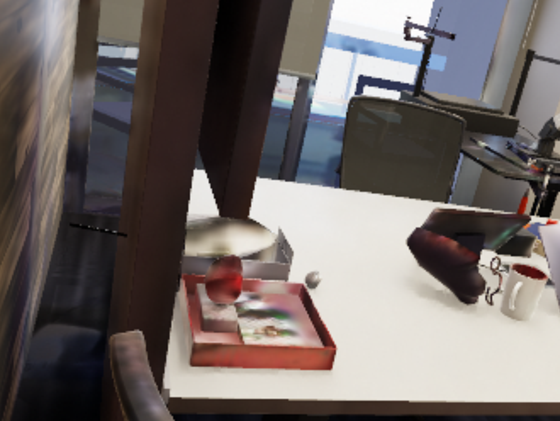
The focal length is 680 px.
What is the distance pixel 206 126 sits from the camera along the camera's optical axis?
1.18 m

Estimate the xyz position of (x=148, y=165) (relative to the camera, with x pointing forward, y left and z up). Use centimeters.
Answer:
(93.2, 17.1, 5.8)

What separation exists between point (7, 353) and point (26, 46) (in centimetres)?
76.2

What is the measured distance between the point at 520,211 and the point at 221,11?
1687mm

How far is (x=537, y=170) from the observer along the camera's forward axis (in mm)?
2436

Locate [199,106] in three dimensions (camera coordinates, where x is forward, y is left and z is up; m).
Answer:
(0.917, 0.103, 0.135)

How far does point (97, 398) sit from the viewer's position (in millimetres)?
2221

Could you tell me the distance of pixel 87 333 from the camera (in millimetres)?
2579

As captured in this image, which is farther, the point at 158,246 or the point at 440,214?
the point at 440,214

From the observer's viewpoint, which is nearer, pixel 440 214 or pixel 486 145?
pixel 440 214

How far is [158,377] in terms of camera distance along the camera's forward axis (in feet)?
3.43

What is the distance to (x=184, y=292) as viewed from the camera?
1256 mm

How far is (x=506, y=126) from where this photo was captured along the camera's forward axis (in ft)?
10.09

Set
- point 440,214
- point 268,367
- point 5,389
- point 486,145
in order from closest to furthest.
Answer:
1. point 268,367
2. point 440,214
3. point 5,389
4. point 486,145

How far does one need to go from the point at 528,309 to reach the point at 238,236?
0.67 metres

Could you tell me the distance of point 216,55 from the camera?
1164 mm

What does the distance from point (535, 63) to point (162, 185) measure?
127.65 inches

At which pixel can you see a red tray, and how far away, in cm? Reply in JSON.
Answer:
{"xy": [238, 355], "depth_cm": 111.4}
